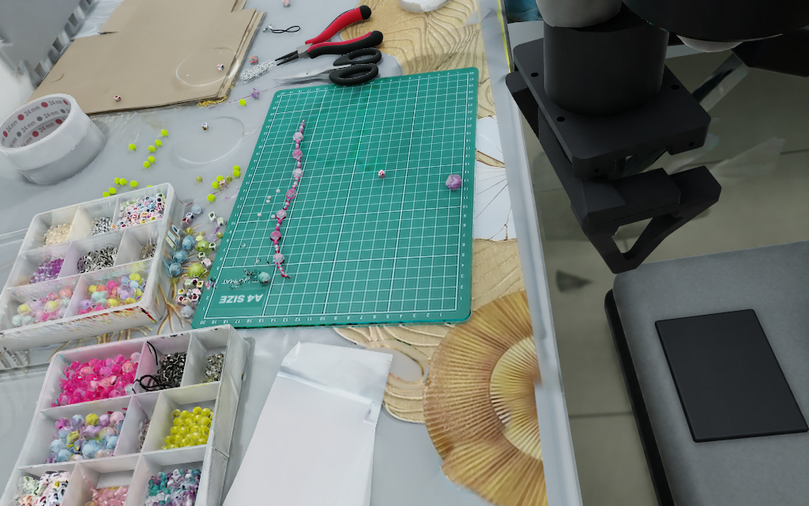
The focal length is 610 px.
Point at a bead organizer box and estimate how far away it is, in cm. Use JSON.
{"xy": [154, 273], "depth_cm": 48.6}
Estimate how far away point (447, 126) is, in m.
0.56
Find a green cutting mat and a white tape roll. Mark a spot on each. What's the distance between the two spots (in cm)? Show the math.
Green cutting mat: pixel (355, 241), depth ≈ 49.3 cm
White tape roll: pixel (58, 101), depth ≈ 65.9 cm
Difference across the image ≈ 37.0 cm
Depth difference = 65.9 - 49.3 = 16.6 cm
Straight-line distance = √(difference across the image² + depth difference²) = √(37.0² + 16.6²) = 40.6 cm
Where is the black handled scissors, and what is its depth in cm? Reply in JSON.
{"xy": [342, 63], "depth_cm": 65.2}
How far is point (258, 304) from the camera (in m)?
0.47
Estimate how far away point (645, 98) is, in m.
0.29
